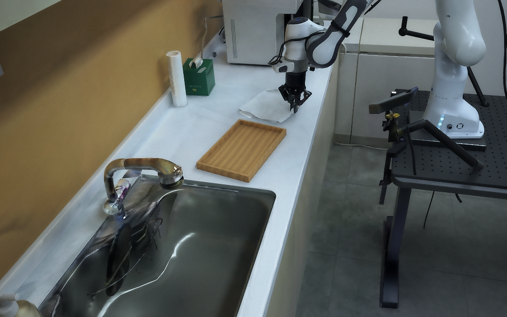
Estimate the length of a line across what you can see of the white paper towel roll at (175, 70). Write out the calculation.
Real size ~ 22.3 cm
Endpoints: (172, 50), (181, 106)
Size in the image = sqrt((181 - 172)**2 + (106 - 50)**2) = 57 px
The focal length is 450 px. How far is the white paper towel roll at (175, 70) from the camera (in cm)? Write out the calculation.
Depth = focal length * real size / size in the image = 450 * 22.3 / 57 = 176.1 cm
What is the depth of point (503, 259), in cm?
219.1
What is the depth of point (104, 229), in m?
1.286
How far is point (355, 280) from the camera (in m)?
2.134
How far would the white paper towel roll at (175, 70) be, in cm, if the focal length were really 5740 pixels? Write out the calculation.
Depth = focal length * real size / size in the image = 5740 * 22.3 / 57 = 2245.6 cm
